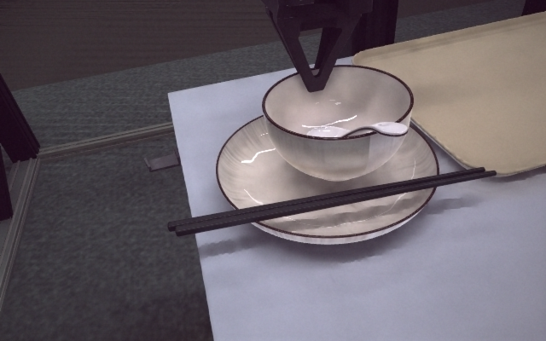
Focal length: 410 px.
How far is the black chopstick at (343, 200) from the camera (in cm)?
29.8
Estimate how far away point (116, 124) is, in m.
1.65
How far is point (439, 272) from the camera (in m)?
0.28
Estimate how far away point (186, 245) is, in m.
1.13
